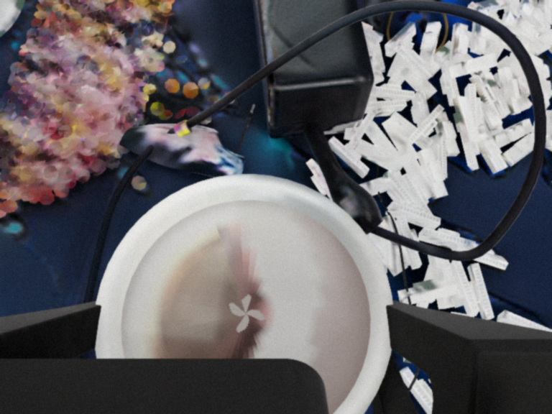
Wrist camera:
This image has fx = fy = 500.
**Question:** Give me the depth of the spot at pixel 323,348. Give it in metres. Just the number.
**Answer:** 0.124

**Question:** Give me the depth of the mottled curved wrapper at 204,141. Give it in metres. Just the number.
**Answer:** 0.287

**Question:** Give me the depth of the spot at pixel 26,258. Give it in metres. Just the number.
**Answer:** 0.277

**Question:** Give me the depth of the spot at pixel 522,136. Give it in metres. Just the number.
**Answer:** 0.310

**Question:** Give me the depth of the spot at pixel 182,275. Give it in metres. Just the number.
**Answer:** 0.132

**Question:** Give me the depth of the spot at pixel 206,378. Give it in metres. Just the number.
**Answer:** 0.068

